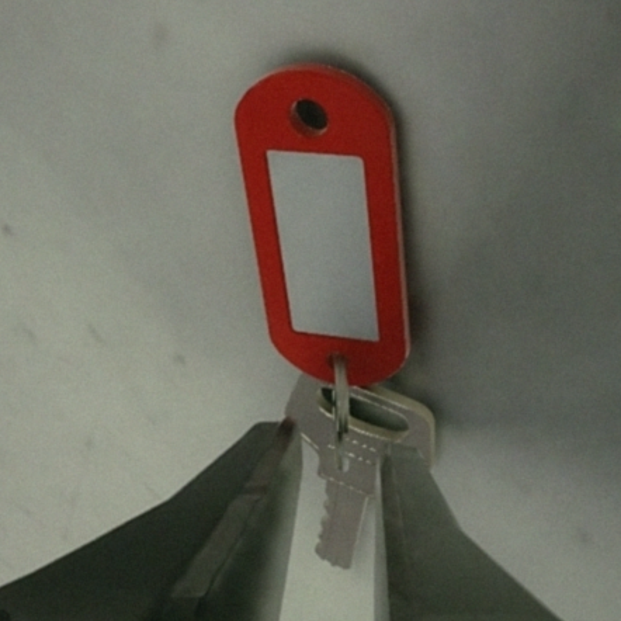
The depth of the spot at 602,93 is eleven centimetres.
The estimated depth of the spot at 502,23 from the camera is eleven centimetres.
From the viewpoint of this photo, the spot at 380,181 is thirteen centimetres away.
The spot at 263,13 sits thirteen centimetres from the camera.
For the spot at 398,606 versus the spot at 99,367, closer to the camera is the spot at 398,606.
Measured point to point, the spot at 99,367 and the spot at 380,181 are nine centimetres apart.
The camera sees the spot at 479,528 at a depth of seventeen centimetres.
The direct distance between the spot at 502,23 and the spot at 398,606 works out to seven centimetres.
